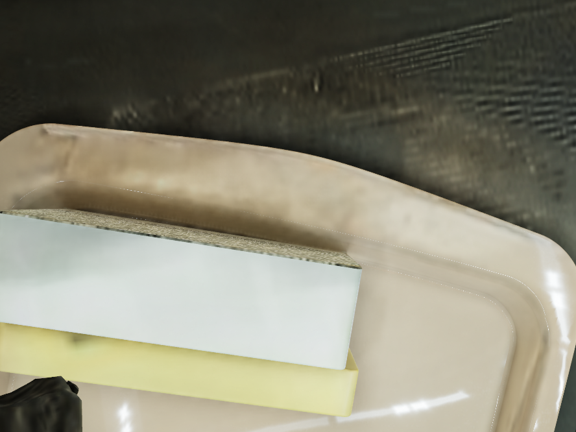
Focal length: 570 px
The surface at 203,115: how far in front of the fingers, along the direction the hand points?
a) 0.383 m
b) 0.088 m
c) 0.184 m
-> b)
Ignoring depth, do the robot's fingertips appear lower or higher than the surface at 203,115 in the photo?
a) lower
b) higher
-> a)
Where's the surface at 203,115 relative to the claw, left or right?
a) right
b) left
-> b)
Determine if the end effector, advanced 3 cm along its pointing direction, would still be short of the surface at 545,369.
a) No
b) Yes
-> b)
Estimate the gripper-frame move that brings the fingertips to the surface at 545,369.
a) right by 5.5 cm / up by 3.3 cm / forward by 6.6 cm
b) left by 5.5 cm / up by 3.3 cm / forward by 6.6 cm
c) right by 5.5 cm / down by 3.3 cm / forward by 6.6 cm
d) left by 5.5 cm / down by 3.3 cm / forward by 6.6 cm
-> c)
